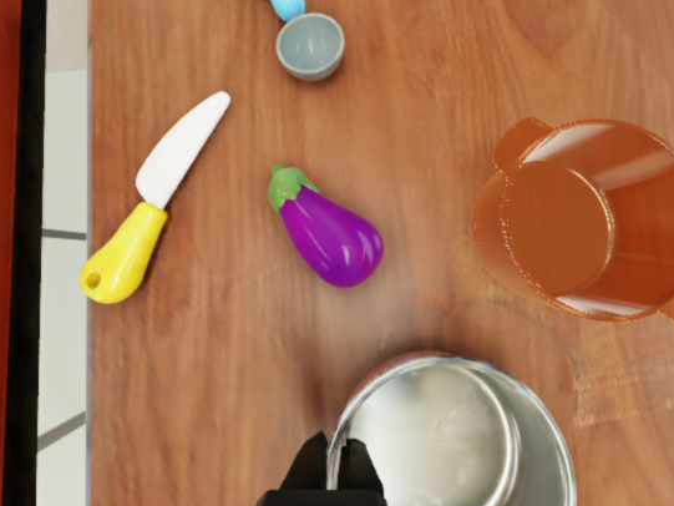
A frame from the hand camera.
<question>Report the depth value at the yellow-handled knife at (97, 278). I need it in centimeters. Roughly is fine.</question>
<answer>The yellow-handled knife at (97, 278) sits about 15 cm away.</answer>
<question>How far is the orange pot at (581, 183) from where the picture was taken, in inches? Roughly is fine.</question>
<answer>Maybe 6 in.</answer>
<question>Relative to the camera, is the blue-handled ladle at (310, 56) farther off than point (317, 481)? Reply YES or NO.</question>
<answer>YES</answer>
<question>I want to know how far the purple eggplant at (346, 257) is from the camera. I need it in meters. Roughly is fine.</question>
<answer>Approximately 0.13 m.</answer>
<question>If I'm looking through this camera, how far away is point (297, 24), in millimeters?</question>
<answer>I'd say 146 mm.</answer>
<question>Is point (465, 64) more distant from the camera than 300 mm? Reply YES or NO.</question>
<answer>NO</answer>
